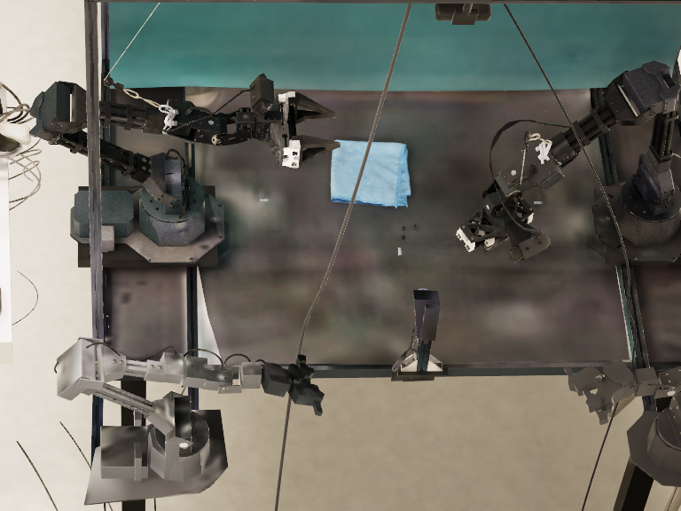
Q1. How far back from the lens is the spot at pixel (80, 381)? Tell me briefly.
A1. The z-distance from the camera to the spot at pixel (80, 381) is 3.9 m.

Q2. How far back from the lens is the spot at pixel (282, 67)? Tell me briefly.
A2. The z-distance from the camera to the spot at pixel (282, 67) is 4.7 m.

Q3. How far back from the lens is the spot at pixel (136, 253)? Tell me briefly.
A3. The z-distance from the camera to the spot at pixel (136, 253) is 4.4 m.

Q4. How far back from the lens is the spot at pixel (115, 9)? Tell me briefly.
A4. The z-distance from the camera to the spot at pixel (115, 9) is 4.6 m.

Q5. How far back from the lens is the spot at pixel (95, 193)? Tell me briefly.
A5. The z-distance from the camera to the spot at pixel (95, 193) is 3.9 m.

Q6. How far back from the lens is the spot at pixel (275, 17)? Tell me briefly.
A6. The z-distance from the camera to the spot at pixel (275, 17) is 4.7 m.

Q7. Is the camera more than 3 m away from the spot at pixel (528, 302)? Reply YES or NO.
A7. YES

